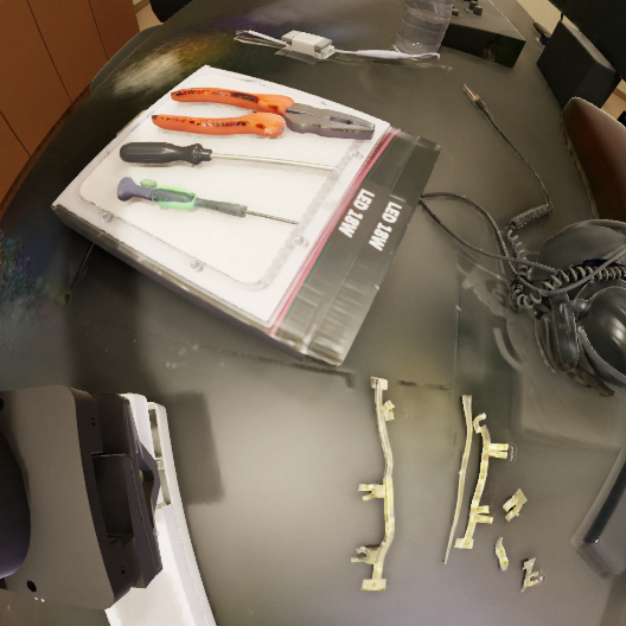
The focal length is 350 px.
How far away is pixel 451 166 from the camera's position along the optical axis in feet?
0.985

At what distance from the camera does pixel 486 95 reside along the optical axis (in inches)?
14.20

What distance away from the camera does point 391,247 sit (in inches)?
8.98

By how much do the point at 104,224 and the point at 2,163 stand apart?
5.073ft

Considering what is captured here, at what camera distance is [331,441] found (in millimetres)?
211

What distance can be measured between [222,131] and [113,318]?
16.6cm

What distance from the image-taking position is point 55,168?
27.1cm

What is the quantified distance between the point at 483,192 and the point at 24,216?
1.495 ft

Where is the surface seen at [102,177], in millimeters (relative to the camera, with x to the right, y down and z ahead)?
(-170, -107, 228)

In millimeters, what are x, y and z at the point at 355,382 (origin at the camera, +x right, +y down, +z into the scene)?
(28, 46, 225)

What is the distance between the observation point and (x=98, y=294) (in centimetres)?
23.1

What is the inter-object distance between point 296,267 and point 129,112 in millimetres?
289

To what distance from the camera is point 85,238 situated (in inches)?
9.68

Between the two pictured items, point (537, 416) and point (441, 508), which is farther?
point (537, 416)

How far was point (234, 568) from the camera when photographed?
0.579 ft

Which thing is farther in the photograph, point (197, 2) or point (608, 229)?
point (197, 2)

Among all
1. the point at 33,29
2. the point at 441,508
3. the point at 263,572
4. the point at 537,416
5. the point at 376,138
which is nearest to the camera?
the point at 263,572
